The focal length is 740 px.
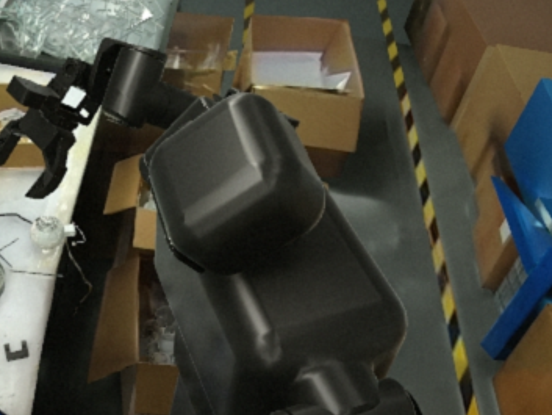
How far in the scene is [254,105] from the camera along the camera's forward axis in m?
0.732

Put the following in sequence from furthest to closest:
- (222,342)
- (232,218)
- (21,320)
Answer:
1. (21,320)
2. (222,342)
3. (232,218)

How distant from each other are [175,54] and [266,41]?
592mm

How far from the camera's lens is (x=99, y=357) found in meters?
1.713

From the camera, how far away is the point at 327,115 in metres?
2.610

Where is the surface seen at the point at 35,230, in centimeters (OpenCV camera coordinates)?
(-44.0, 4.3, 132.1)

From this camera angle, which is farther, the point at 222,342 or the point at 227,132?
the point at 222,342

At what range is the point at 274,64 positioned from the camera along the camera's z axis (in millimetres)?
2694

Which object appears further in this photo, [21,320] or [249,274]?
[21,320]

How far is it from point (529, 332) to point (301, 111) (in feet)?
3.357

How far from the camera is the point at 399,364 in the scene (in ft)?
7.508

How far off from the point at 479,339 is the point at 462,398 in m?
0.258

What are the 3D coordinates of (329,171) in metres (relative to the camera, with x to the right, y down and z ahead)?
(0.199, -0.136, 2.857)

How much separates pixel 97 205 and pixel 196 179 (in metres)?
1.527

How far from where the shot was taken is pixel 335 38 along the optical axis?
2.901m

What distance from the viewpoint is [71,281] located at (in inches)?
87.91

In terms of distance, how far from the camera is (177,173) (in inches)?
28.64

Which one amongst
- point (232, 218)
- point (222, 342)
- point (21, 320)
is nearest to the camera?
point (232, 218)

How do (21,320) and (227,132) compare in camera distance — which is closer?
(227,132)

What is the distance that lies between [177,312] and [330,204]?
0.241 metres

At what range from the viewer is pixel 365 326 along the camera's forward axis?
76.5cm

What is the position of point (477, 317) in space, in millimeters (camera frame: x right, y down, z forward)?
(658, 360, 2506)

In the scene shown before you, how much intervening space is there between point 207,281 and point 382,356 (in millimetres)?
200
